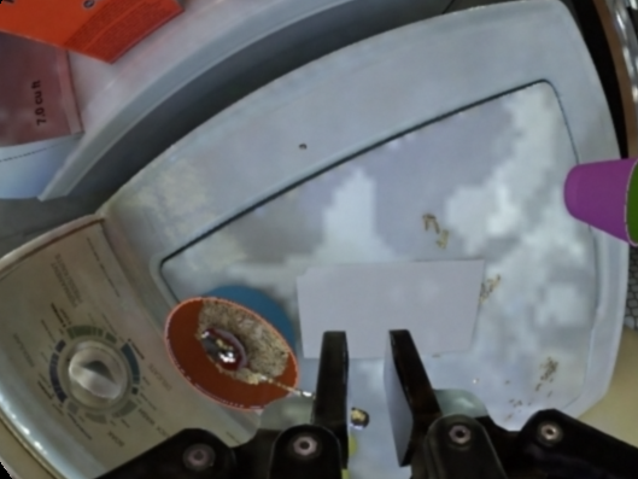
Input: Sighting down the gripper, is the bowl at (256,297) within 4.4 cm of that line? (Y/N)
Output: N.
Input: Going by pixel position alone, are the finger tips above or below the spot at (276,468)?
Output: Above.
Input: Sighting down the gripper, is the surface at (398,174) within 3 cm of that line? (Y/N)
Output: N.
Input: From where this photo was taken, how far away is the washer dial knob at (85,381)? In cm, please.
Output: ~13.2 cm.
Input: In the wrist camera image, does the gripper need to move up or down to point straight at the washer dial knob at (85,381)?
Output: Down.
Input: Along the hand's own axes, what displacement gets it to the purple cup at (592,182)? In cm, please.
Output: Right 21.5 cm, up 6.1 cm and forward 10.5 cm.
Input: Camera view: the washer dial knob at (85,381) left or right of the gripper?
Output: Left.
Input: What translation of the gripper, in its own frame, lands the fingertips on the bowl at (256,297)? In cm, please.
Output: Left 7.4 cm, down 4.2 cm and forward 12.5 cm.
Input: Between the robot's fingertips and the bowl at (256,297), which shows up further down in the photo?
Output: The robot's fingertips.
